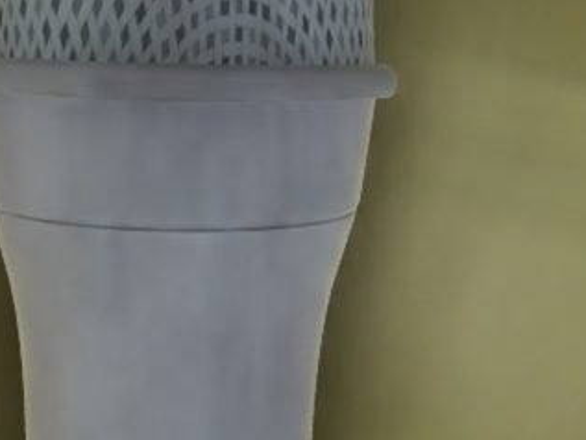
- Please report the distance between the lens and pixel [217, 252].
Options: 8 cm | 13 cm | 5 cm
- 13 cm
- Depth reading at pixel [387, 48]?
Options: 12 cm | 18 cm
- 18 cm
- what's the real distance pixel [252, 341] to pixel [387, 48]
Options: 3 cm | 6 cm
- 6 cm
